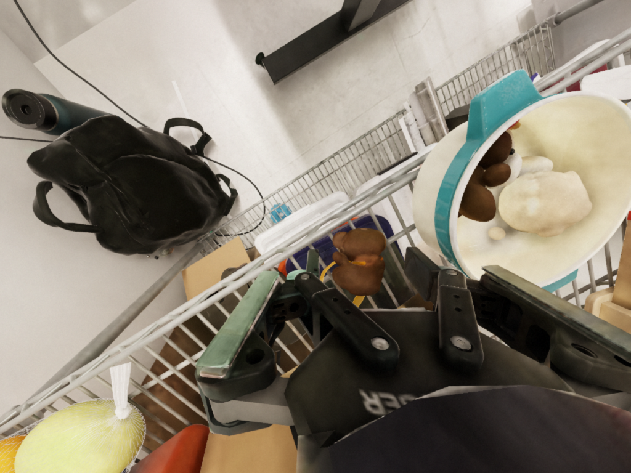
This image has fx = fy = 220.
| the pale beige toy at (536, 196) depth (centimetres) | 16.7 |
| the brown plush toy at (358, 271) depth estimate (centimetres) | 17.1 |
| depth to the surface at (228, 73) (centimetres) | 75.1 |
